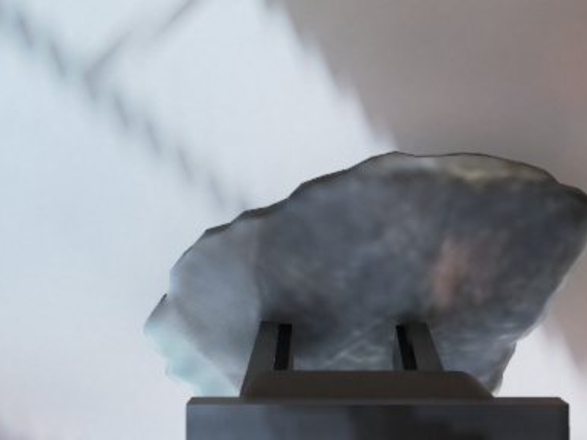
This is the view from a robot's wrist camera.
**Question:** What's the depth to point 538,298 (cm)?
**Answer:** 13.5

**Question:** I need the actual distance from point 548,182 to point 537,228, not the on-screen one. Report lengths in cm.
**Answer:** 1.1

**Question:** depth of point 575,239
Report lengths in cm.
**Answer:** 12.5

**Question:** Is the camera more than 30cm away from point 239,231? Yes or no?
**Answer:** no

**Question:** Compute the depth difference, point 548,182 minus point 447,422. Report lengths in cm.
**Answer:** 7.5

**Question:** Give an estimate of the distance between point 447,422 and point 538,298. Report lengths in cm.
**Answer:** 10.3

**Question:** Please report the distance between the lens and point 315,196. Report lengths in cm.
**Answer:** 12.1

**Question:** Kindly provide the distance between point 315,196 and point 239,231. Report lengths in cm.
**Answer:** 1.9

